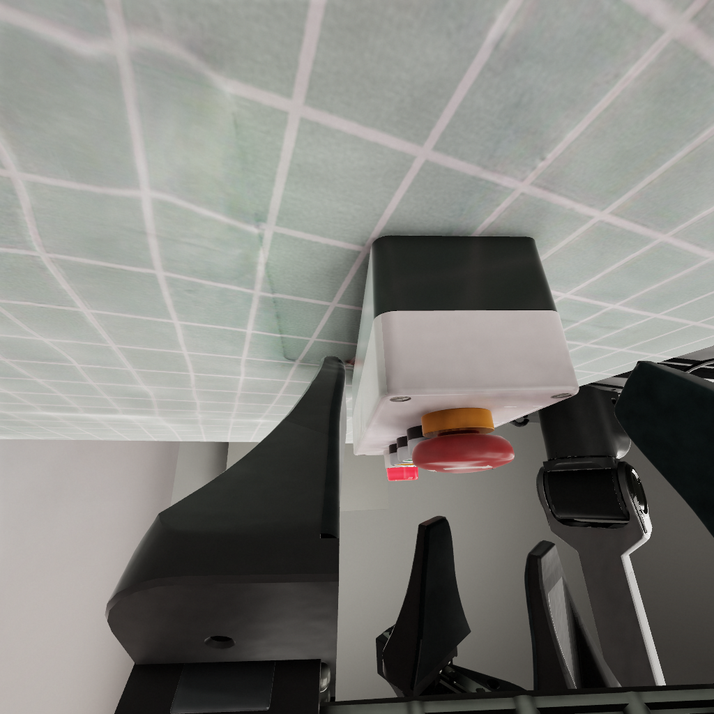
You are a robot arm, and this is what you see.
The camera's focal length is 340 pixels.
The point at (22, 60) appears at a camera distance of 74mm.
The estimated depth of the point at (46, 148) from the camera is 93mm.
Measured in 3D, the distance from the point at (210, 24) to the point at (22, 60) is 43mm.
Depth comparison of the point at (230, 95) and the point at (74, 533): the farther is the point at (74, 533).
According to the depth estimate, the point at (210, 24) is 69mm from the camera.
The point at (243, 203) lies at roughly 112mm from the camera.
